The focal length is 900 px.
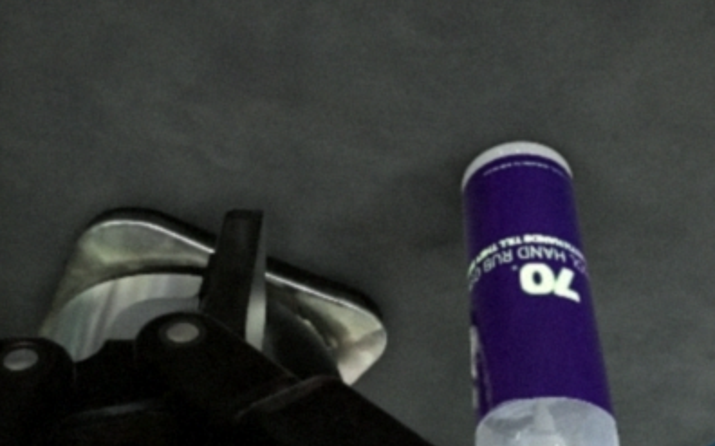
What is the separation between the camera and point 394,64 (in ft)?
1.198

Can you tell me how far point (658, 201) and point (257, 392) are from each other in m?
0.346

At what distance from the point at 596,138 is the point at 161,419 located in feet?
1.026

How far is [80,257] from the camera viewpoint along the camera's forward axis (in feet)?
1.418

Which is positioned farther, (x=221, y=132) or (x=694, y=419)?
(x=694, y=419)

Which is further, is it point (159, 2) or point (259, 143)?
point (259, 143)

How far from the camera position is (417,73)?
14.48 inches

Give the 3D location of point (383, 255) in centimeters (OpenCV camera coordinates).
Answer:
(1.3, 1.6, 44.3)

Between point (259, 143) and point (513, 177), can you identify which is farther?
point (259, 143)

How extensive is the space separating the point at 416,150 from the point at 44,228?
0.614ft

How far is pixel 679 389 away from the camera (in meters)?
0.509

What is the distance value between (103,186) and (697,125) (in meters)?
0.261

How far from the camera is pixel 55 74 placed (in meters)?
0.374

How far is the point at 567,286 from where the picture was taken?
331 mm

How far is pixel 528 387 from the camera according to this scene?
0.979 feet

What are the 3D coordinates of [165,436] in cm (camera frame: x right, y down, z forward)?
(-2.3, 2.6, 10.8)

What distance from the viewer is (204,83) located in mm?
375

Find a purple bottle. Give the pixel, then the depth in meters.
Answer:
[549, 362], 0.304 meters
